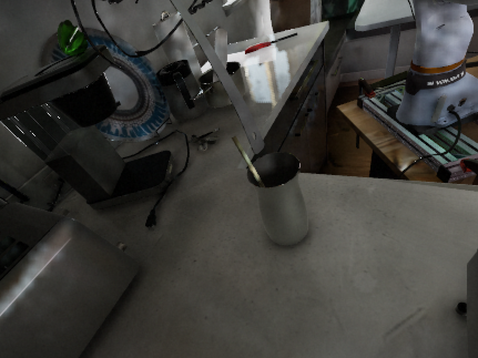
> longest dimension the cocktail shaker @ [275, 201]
16.9 centimeters
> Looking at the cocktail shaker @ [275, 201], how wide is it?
7.2 centimeters
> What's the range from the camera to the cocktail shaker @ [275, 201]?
36.9 centimeters
